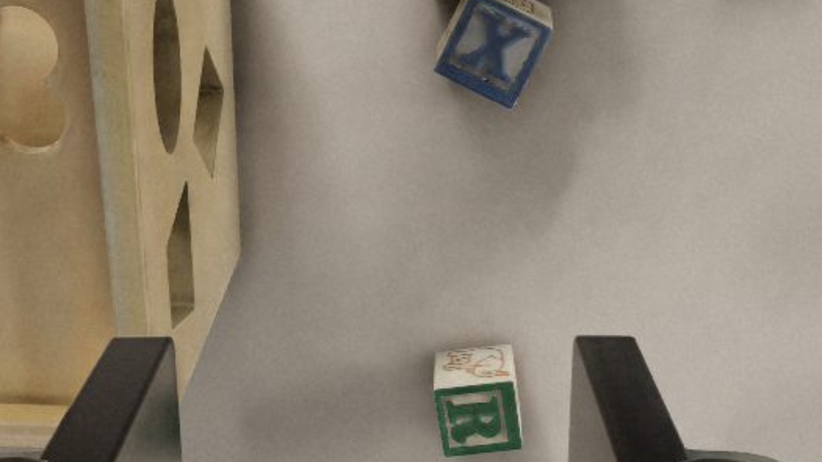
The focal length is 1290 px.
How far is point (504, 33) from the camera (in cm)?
41.7
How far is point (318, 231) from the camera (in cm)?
48.4
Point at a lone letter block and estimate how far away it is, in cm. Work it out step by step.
Location: (472, 400)
Endpoints: (470, 348), (482, 452)
Span in pixels = sqrt((482 - 470)**2 + (452 - 348)**2) = 105 px
Physical span ~ 4.1 cm
Depth = focal length * physical span / span in pixels = 1290 * 4.1 / 105 = 50.4 cm
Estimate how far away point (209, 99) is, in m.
0.439
